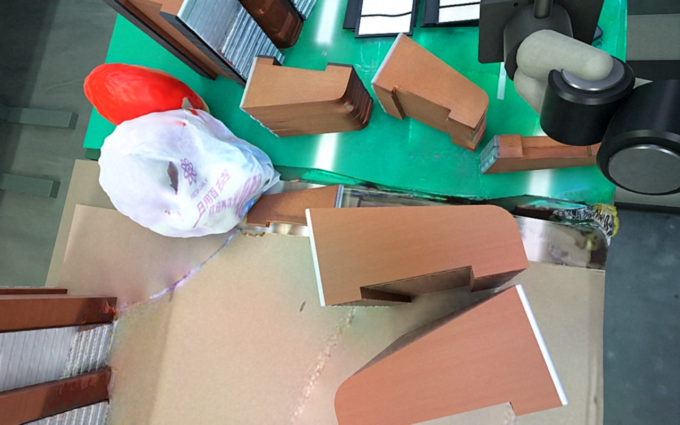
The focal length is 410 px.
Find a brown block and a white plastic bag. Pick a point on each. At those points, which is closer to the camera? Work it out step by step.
Brown block: pixel (358, 260), depth ≈ 32.0 cm
White plastic bag: pixel (171, 149), depth ≈ 58.5 cm
Comparison: 32.0 < 58.5
Closer to the camera: brown block
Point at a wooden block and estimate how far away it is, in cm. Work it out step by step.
Position in the image: (438, 86)
Edges: (384, 58), (483, 116)
Size in pixels = √((483 - 384)² + (116 - 58)²) = 115 px
Actual size ≈ 15.6 cm
Distance from the camera = focal length · actual size / size in pixels = 410 · 15.6 / 115 = 55.6 cm
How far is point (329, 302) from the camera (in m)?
0.321
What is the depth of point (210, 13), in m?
0.564
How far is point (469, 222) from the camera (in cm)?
30.1
